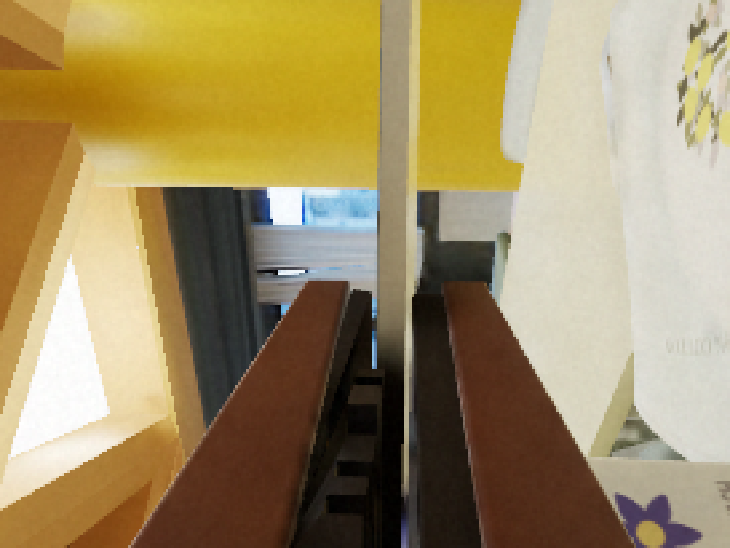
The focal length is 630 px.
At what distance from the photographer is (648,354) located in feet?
1.672

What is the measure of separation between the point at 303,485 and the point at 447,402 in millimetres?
12

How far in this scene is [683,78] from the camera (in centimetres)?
47.5

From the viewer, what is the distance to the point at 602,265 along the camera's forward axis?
68.5 centimetres

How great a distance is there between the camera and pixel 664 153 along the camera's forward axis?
0.503 meters

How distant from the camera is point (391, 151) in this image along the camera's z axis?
0.052m

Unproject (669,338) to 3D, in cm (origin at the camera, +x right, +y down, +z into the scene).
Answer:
(24.0, 5.0, 47.4)

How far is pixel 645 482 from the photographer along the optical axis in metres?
0.215

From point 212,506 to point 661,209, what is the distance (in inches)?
21.42

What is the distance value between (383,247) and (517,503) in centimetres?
2.6

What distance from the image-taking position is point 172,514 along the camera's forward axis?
31mm

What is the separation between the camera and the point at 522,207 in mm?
1156

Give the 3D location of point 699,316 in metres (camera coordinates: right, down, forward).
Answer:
(0.243, 0.031, 0.437)

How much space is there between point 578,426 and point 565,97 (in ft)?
1.474

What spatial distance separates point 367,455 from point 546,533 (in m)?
0.012

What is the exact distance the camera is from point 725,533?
201 mm

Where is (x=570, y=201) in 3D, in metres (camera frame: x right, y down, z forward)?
(0.279, -0.097, 0.823)
